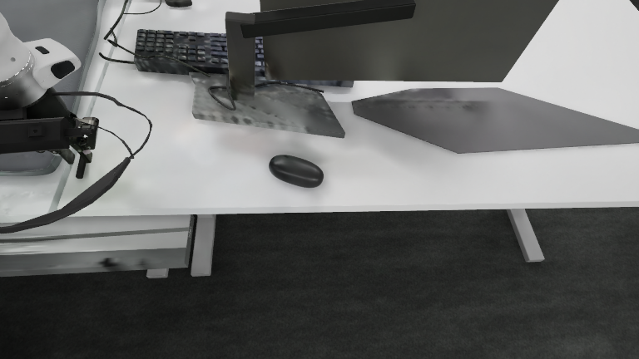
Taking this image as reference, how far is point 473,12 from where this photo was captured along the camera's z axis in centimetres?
64.6

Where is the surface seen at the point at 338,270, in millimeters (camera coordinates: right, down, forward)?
(74, 362, 1394)

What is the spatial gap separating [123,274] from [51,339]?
0.286m

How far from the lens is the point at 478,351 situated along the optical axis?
1.279 m

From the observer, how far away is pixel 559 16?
1052mm

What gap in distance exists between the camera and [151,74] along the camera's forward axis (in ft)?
2.631

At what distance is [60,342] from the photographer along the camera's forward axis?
119.1cm

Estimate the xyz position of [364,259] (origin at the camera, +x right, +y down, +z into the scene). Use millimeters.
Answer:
(181, 327, 1425)

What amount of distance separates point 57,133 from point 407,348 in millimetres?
1239

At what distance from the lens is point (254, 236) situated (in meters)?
1.440

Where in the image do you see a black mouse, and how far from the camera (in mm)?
[285,170], 659 mm

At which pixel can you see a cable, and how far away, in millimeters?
(154, 56), 775 millimeters

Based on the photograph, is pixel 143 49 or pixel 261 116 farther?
pixel 143 49

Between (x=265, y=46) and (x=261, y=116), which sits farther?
(x=261, y=116)

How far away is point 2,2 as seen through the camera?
0.886m

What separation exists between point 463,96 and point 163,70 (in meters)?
0.702

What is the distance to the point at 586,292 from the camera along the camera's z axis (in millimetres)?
1425

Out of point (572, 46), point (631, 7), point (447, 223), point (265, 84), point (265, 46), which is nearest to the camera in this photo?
point (265, 46)

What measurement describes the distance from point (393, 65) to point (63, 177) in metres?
0.684
